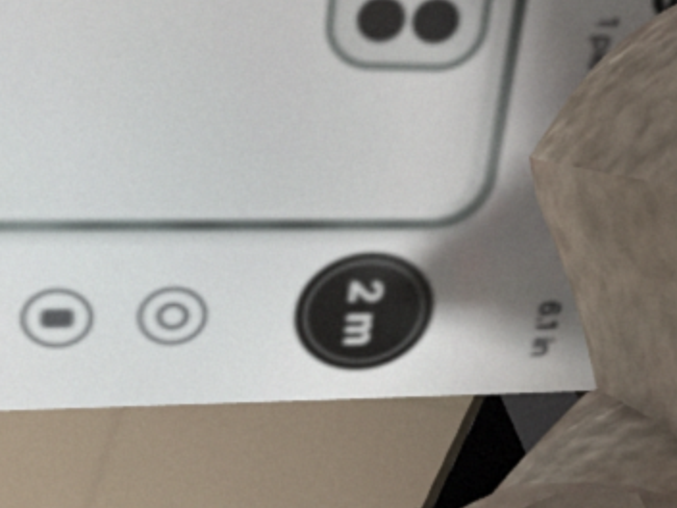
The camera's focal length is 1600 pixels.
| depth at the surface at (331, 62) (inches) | 8.3 |
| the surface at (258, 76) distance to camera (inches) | 8.3 |
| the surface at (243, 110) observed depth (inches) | 8.3 |
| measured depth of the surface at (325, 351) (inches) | 9.3 |
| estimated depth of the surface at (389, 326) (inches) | 9.2 |
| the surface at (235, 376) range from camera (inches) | 9.2 |
